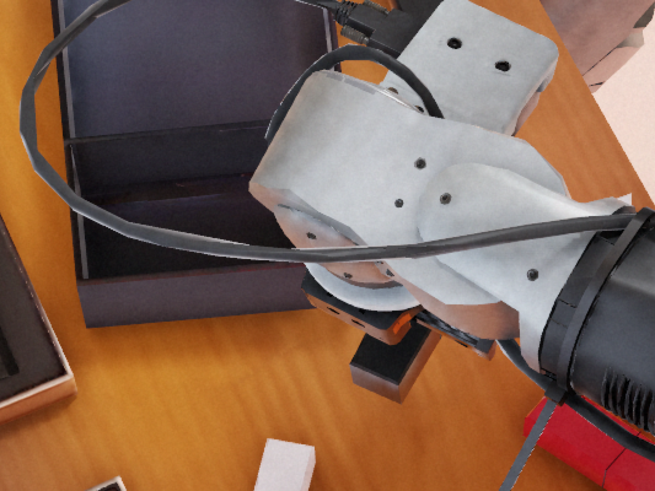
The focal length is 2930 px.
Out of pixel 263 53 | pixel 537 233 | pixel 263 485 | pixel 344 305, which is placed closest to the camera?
pixel 537 233

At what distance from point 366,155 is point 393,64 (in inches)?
1.54

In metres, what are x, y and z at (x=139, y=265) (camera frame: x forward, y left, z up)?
(1.247, 0.080, -0.009)

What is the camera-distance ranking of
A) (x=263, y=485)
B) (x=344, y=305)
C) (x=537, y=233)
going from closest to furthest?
(x=537, y=233), (x=344, y=305), (x=263, y=485)

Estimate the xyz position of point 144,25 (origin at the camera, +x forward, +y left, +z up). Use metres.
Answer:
(1.295, 0.081, 0.098)

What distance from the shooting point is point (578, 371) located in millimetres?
899

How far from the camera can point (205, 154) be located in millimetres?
1245

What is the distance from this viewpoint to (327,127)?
0.929 meters

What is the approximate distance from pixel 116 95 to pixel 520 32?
0.284 metres

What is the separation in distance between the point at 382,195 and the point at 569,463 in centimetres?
31.5

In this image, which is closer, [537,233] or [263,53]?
[537,233]

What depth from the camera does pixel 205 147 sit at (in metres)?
1.239

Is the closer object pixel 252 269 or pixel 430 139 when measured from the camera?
pixel 430 139

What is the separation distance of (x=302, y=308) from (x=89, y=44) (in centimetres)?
15.8

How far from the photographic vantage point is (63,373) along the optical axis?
1208mm

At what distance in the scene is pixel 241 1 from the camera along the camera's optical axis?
1300 mm

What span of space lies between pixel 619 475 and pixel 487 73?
22.6cm

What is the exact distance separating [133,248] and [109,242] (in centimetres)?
1.0

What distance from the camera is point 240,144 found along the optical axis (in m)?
1.240

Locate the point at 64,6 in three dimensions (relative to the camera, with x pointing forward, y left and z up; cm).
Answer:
(130.0, 11.7, 10.6)

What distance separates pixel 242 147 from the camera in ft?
4.078

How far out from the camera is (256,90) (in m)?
1.281
